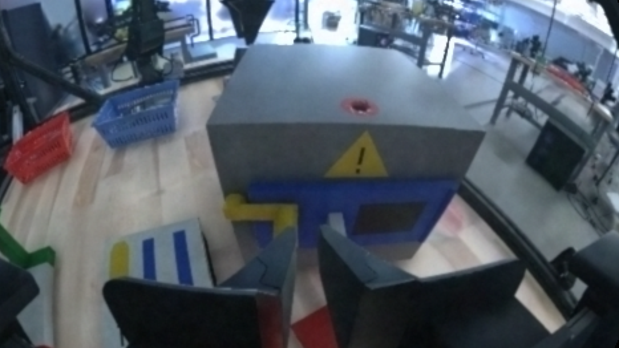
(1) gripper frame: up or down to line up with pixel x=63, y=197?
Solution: In gripper coordinates, pointing straight at pixel x=63, y=197 requires the gripper to move down.
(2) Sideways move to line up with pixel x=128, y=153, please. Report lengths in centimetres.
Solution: The TCP must translate sideways to align with pixel x=128, y=153, by 26.8 centimetres to the left.
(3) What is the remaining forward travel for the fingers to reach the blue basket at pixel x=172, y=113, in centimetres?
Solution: Measured along the approach axis, the fingertips are short of the blue basket at pixel x=172, y=113 by 27.2 centimetres.
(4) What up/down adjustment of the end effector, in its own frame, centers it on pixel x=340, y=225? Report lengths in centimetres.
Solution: The gripper's vertical error to pixel x=340, y=225, expressed in its own frame, is 1.3 centimetres down.
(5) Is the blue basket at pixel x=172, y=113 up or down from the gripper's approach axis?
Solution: To aim directly at the blue basket at pixel x=172, y=113, the end effector must shift, in its own frame, up.
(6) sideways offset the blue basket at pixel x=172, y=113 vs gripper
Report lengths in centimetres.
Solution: The off-center distance of the blue basket at pixel x=172, y=113 from the gripper centerline is 18.8 centimetres to the left.
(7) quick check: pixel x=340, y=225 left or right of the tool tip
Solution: Relative to the gripper, pixel x=340, y=225 is on the right.
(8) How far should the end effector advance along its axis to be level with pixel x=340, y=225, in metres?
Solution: The forward distance from the fingertips along the approach axis to pixel x=340, y=225 is 0.037 metres.
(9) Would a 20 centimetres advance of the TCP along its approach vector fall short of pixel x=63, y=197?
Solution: no
